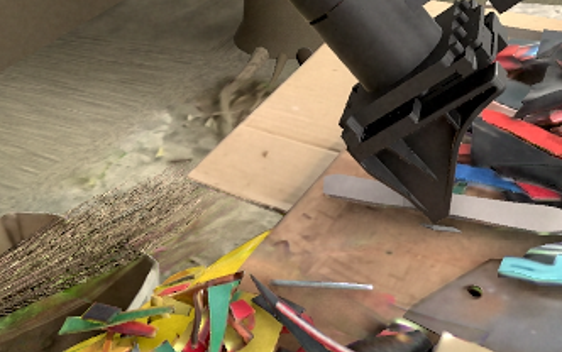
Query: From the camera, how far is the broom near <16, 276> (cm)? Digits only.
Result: 133.5
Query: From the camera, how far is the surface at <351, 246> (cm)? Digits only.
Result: 47.1
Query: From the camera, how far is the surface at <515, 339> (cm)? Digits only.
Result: 39.9
